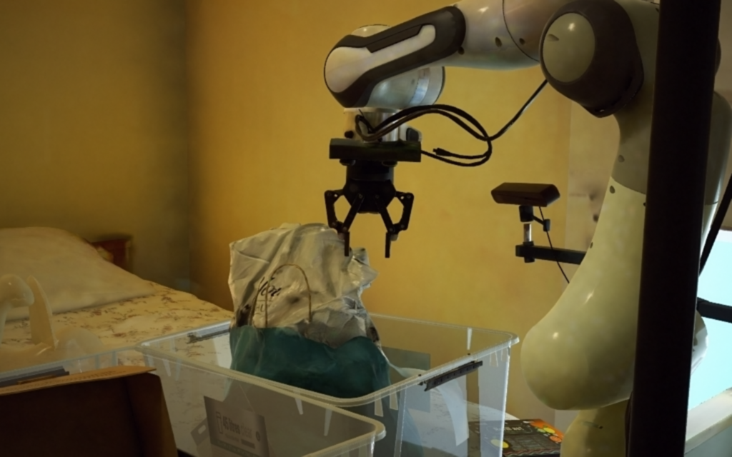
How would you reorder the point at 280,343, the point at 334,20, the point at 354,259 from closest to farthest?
the point at 280,343 → the point at 354,259 → the point at 334,20

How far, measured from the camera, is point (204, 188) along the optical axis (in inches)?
125.46

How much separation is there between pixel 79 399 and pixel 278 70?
5.626ft

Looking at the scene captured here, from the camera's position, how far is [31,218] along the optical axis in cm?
286.0

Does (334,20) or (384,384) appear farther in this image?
(334,20)

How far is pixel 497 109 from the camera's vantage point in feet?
6.59

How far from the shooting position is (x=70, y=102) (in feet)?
9.54

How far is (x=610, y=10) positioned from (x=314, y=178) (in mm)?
1860

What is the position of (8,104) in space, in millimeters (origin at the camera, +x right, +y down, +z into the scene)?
(-1200, -417, 2759)

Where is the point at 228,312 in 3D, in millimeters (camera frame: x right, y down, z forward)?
(-416, 254, 2483)

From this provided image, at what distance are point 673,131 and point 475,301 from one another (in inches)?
63.76

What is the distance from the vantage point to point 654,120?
1.762 ft

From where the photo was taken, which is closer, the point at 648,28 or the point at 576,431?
the point at 648,28

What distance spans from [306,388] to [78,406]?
33.0 centimetres

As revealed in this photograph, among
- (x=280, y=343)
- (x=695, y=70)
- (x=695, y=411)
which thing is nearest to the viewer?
(x=695, y=70)

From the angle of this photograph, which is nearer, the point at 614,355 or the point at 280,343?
the point at 614,355

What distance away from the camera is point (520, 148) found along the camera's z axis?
1963 millimetres

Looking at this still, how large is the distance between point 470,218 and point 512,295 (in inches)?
9.04

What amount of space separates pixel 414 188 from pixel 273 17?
86.6 cm

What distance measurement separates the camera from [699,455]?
55.07 inches

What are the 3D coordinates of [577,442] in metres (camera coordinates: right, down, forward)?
(0.239, 0.242, 0.930)

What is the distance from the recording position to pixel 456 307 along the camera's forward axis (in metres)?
2.18

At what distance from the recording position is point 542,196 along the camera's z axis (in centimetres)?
141.6
